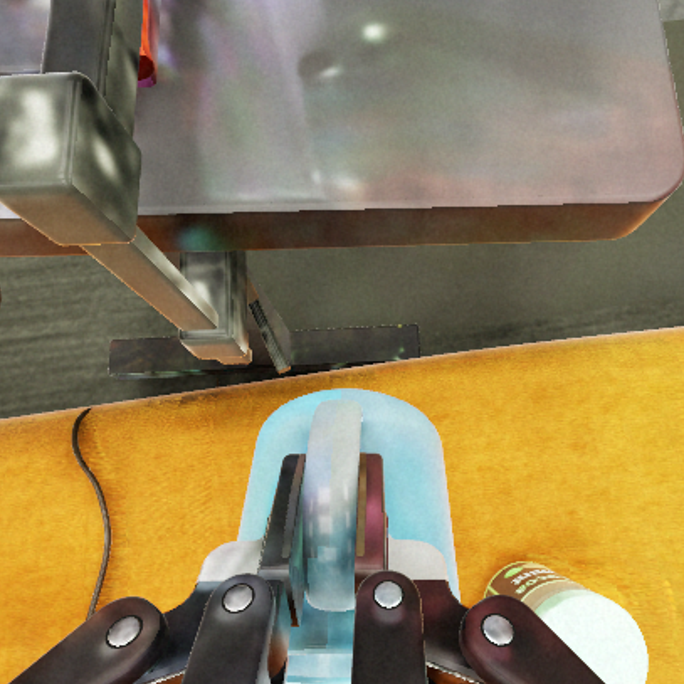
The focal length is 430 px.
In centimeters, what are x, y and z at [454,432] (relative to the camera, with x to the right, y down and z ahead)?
(11.5, 9.6, 41.8)

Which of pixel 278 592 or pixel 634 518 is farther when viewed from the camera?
pixel 634 518

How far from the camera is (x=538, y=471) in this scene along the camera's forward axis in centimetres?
39.2

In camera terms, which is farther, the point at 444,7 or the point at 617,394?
the point at 617,394

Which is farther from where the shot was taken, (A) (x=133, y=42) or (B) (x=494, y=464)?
(B) (x=494, y=464)

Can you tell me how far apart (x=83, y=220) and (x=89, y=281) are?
3.333 ft

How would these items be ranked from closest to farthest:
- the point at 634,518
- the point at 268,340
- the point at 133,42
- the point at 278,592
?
the point at 278,592, the point at 133,42, the point at 268,340, the point at 634,518

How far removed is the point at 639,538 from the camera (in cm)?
36.3

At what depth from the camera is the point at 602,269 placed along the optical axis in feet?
3.06

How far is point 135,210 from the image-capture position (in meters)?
0.12

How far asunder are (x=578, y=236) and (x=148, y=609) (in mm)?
174

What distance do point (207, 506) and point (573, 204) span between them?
39.3 centimetres

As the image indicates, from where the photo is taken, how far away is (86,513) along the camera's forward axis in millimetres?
418

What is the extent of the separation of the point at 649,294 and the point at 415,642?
107.5 cm

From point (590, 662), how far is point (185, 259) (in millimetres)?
339

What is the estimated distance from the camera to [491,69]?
6.41 inches

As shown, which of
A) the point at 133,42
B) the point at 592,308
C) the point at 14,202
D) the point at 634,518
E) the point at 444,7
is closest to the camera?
the point at 14,202

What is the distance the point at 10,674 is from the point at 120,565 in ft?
0.43

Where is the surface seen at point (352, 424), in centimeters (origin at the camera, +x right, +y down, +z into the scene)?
(0.3, 2.4, 11.7)

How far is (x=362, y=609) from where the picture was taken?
0.07m

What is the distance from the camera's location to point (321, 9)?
175 millimetres

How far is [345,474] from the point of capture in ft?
0.34

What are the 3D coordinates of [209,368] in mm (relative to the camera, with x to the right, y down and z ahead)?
(-240, 62, 819)
